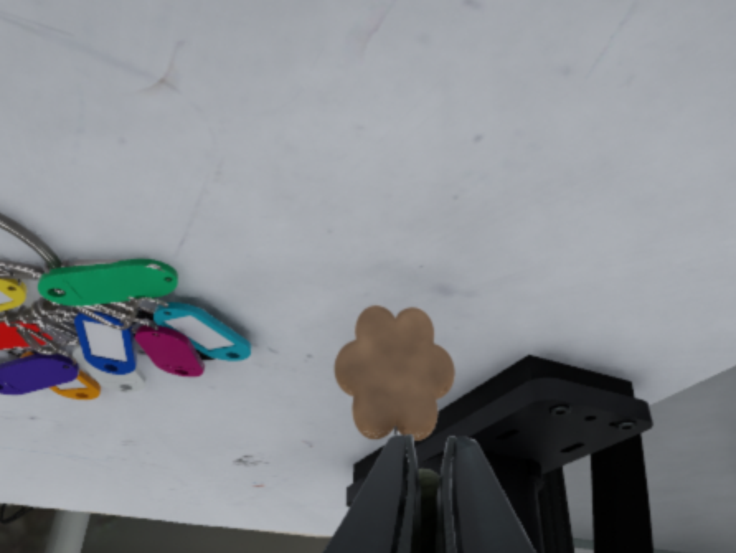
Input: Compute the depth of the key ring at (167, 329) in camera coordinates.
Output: 27.3 cm
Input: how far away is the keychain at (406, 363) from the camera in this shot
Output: 21.6 cm
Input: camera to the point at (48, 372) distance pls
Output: 31.0 cm
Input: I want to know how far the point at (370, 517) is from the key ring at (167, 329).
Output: 21.4 cm
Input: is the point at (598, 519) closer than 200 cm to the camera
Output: Yes
